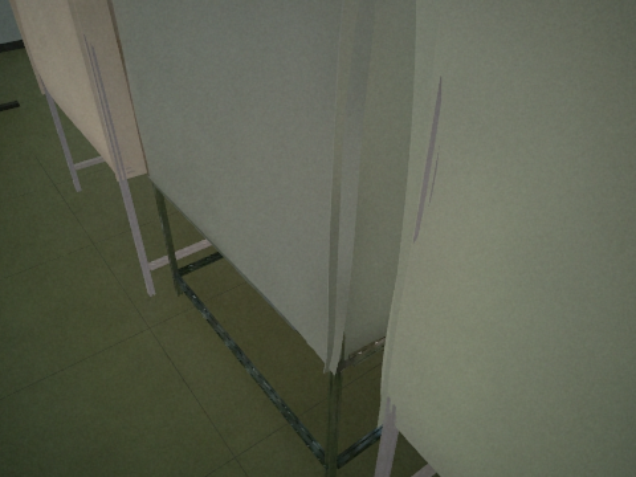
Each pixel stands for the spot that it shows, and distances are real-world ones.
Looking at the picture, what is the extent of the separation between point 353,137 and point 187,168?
88.3 cm

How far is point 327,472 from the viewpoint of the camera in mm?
1761

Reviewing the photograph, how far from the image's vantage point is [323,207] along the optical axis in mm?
1128

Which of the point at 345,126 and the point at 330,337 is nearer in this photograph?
the point at 345,126

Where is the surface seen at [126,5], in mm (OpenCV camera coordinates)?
(-595, -724, 1581)

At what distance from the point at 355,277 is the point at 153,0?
36.21 inches

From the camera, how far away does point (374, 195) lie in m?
1.118

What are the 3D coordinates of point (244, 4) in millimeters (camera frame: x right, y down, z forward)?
(-148, -472, 1040)

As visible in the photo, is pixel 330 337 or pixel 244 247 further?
pixel 244 247

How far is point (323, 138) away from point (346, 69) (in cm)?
16.0

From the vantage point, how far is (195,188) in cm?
172.0

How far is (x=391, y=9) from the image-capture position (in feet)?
2.888

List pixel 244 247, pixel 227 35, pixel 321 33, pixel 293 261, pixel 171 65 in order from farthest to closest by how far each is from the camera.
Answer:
pixel 244 247 > pixel 171 65 > pixel 293 261 > pixel 227 35 > pixel 321 33

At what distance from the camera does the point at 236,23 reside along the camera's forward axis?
3.569 ft

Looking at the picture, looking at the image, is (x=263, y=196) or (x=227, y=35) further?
(x=263, y=196)

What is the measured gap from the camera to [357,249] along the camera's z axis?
118.8 cm

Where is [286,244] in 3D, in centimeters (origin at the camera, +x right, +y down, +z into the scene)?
(-8.0, 1.5, 132.9)

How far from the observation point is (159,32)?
1.420m

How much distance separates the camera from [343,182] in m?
1.042

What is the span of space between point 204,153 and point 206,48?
0.354 metres

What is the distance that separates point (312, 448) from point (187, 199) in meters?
0.978

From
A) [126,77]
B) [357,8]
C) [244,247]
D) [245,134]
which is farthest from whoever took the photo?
[126,77]

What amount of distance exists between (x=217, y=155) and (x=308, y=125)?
478mm
